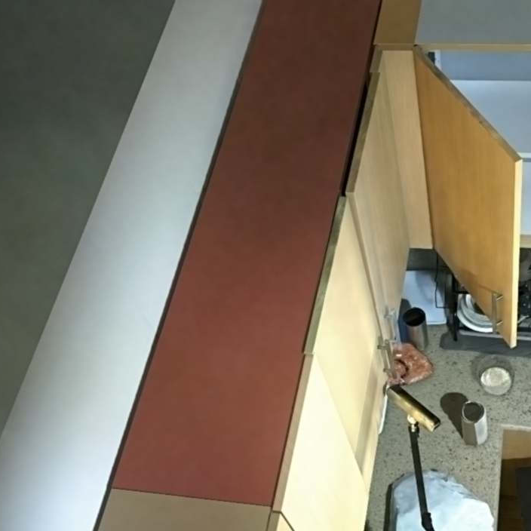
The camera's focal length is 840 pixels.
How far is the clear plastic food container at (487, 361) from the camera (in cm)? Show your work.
Real size ≈ 14.1 cm
Edges: (482, 387), (510, 359)
Size in pixels = √((510 - 482)² + (387 - 359)²) = 40 px
Depth = focal length · real size / size in pixels = 840 · 14.1 / 40 = 296.1 cm
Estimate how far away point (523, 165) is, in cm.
258.8
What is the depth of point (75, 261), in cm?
129.8
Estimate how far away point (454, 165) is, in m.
2.020
